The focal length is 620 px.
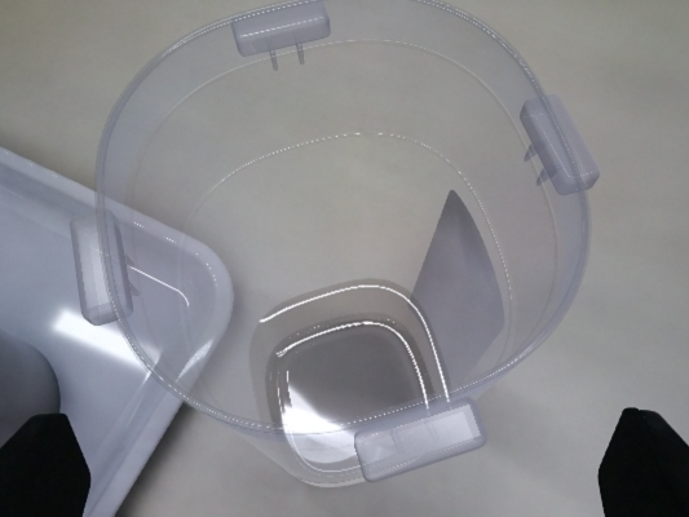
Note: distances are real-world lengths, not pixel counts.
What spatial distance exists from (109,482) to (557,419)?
172 mm

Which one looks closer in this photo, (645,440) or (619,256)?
(645,440)

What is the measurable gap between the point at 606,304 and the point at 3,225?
270mm

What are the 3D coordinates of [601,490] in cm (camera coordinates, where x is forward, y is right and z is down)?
(11.9, 4.9, 4.5)

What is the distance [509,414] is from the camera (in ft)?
0.814

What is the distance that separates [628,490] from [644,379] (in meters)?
0.164

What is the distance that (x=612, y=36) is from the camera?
1.074ft

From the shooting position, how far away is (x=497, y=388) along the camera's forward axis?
253mm

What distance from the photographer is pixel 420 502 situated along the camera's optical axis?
23.6 cm

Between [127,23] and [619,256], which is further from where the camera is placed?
[127,23]

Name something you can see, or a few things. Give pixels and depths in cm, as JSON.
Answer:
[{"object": "clear plastic pitcher", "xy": [325, 207], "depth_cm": 18.1}]

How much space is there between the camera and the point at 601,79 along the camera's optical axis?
0.316m

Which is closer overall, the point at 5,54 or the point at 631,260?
the point at 631,260

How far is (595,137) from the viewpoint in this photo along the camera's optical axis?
302mm

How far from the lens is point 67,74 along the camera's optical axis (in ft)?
1.062

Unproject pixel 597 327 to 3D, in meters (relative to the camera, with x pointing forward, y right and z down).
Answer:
(0.262, 0.107, 0.029)

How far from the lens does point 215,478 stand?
241 mm

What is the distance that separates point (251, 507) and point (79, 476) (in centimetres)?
13.0
